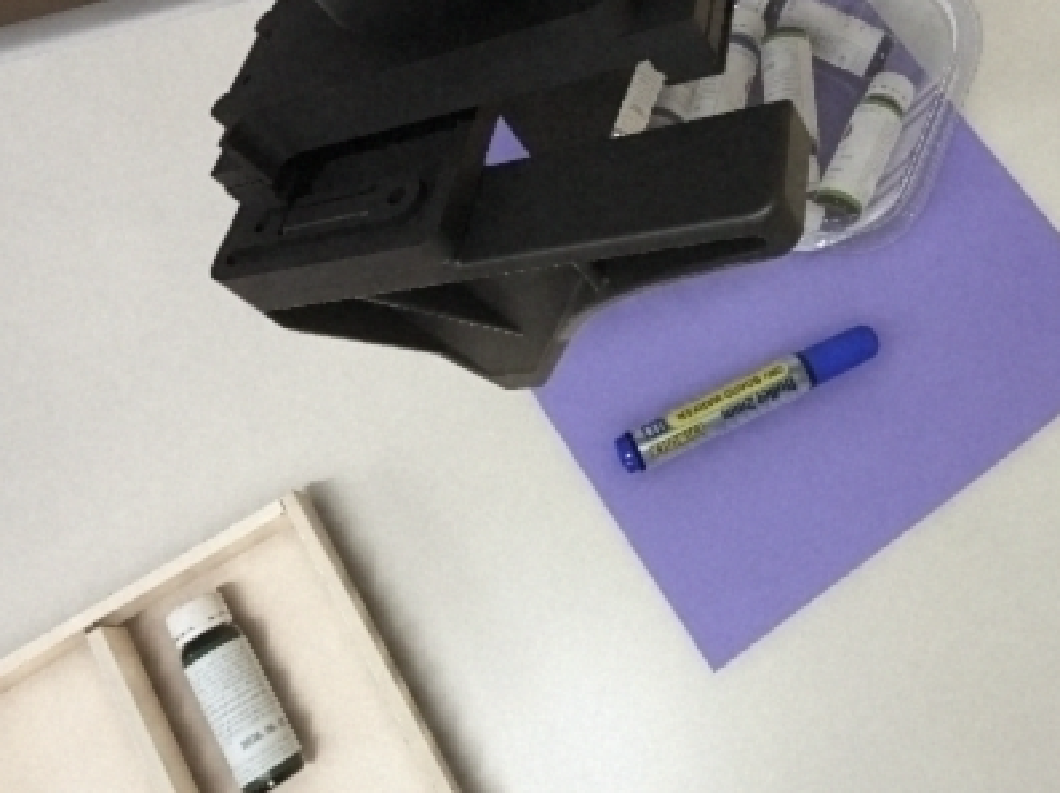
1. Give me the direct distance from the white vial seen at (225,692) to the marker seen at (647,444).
approx 190 millimeters
